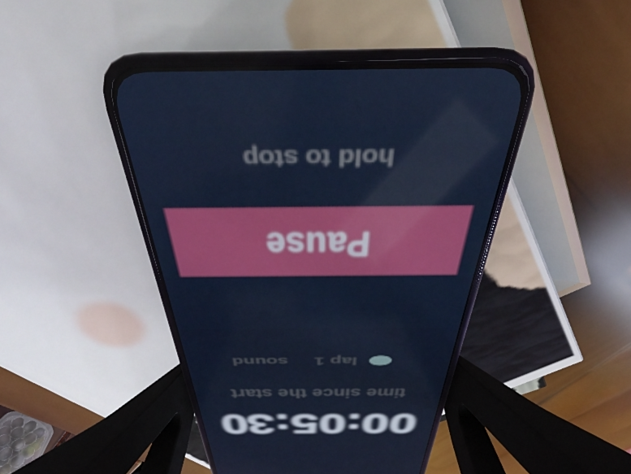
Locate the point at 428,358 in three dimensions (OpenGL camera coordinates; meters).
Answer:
(0.031, -0.033, -0.095)

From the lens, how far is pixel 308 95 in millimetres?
65

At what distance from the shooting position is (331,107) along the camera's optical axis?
66 millimetres

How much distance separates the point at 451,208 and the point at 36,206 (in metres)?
0.118

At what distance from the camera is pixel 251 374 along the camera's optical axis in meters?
0.097

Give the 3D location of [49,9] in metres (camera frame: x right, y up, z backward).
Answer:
(-0.060, 0.051, -0.084)

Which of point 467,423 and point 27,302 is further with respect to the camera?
point 27,302

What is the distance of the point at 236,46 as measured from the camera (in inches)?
3.55

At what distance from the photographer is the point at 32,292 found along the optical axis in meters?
0.125

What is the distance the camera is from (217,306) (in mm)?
86

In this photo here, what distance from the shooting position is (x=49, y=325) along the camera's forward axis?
0.134m

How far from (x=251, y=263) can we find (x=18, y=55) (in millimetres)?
76

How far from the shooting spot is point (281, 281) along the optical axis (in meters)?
0.083

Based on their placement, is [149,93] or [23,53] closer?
[149,93]

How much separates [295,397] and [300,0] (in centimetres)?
10.3

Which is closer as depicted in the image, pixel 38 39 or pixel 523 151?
pixel 38 39

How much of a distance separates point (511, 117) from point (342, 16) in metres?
0.047
